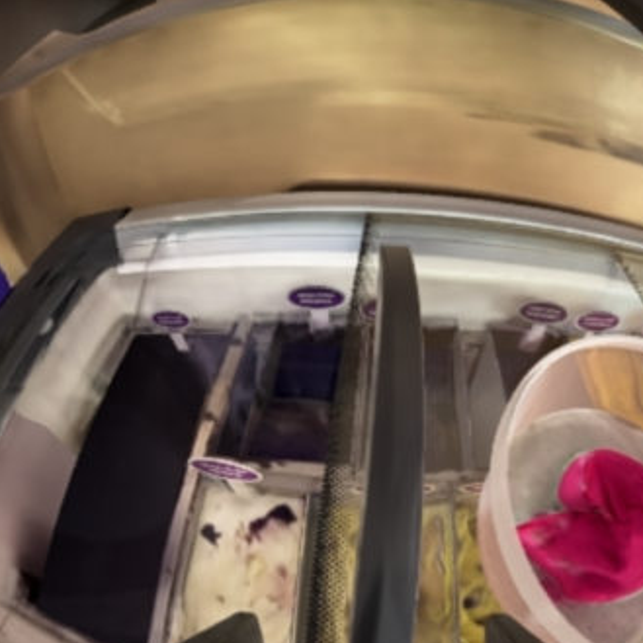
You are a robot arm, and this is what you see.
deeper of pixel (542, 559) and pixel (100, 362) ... Pixel (100, 362).
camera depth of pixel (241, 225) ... 18.2 inches.
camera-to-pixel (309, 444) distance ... 15.7 inches.
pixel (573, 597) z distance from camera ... 4.7 inches.
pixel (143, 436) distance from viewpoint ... 22.6 inches.
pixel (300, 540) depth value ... 12.1 inches.
